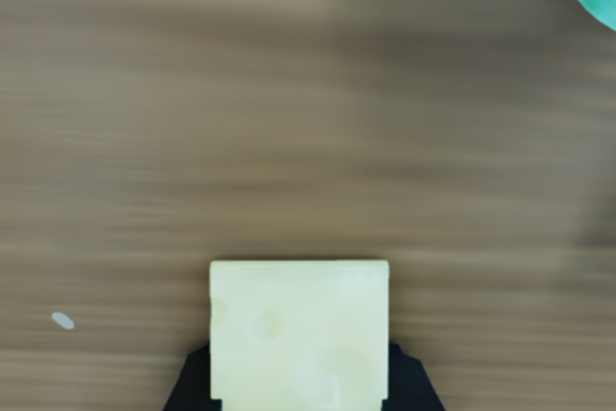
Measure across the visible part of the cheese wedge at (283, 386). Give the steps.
Actual size ≈ 3.6 cm
Edges: (210, 386), (387, 386)
Size in the image = 387 - 210 = 177 px
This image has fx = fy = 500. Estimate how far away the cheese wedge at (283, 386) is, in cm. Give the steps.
Depth = focal length · actual size / size in the image = 500 · 3.6 / 177 = 10.2 cm
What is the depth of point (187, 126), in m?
0.085
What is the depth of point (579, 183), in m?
0.092
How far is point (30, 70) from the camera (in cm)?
7.9
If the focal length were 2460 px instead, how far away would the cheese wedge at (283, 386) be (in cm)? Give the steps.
Depth = focal length · actual size / size in the image = 2460 · 3.6 / 177 = 50.0 cm
